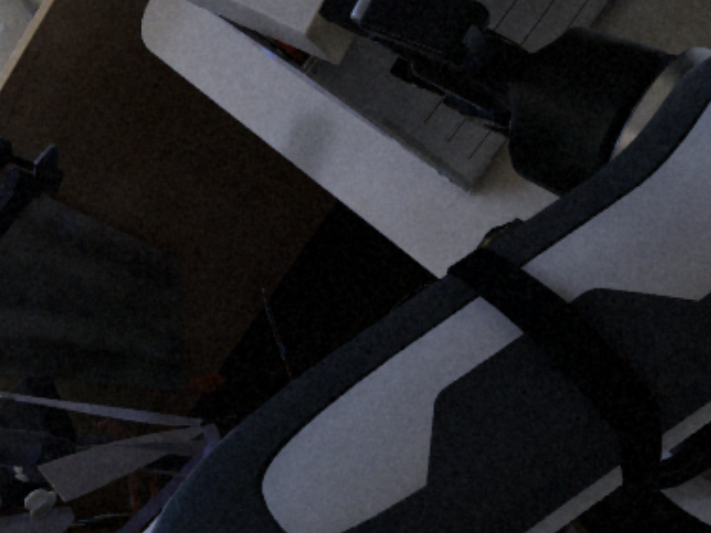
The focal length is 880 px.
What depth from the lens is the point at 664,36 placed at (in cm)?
71.4

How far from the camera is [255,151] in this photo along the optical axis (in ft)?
4.628

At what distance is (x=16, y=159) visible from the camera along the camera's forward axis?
0.760 m

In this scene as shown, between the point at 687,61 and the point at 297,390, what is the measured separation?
0.244 m

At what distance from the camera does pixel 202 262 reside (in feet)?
4.847

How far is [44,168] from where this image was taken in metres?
0.782

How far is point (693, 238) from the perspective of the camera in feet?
0.674

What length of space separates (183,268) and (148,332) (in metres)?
0.124

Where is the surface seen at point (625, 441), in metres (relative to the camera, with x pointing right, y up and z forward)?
(0.056, -0.037, 0.186)

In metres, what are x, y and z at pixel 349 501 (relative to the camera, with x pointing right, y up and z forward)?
(-0.001, -0.050, 0.187)

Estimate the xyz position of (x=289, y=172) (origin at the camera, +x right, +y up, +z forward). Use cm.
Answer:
(-11.3, 16.1, 149.9)

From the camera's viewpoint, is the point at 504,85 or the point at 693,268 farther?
the point at 504,85

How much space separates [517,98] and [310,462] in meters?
0.250

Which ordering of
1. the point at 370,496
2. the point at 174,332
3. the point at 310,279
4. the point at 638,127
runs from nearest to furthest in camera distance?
the point at 370,496 → the point at 638,127 → the point at 174,332 → the point at 310,279

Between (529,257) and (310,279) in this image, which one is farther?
(310,279)

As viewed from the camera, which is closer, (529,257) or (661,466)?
(529,257)

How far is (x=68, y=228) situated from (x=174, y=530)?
42.58 inches

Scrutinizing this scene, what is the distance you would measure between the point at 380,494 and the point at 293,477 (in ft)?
0.068

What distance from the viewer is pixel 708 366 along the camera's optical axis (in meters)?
0.190

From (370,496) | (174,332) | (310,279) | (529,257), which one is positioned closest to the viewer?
(370,496)

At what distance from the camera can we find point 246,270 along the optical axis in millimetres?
1572

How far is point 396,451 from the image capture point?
19.1 cm

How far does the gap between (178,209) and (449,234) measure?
2.283ft
